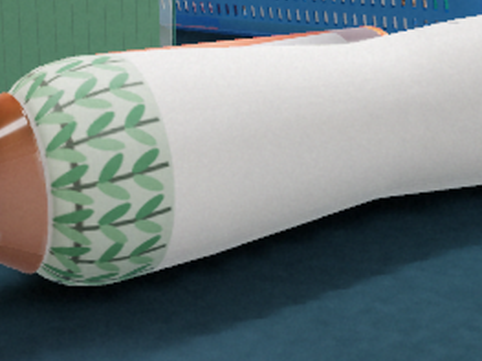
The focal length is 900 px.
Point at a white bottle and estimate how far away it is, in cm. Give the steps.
Location: (281, 123)
Endpoints: (247, 47), (274, 232)
Apparent size = √((274 − 247)² + (232 − 47)²) = 187 px
True size ≈ 5.4 cm
Distance from the camera = focal length × true size ÷ apparent size = 900 × 5.4 ÷ 187 = 26.0 cm
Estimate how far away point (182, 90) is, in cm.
23.9
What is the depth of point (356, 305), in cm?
24.2
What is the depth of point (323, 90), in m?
0.265
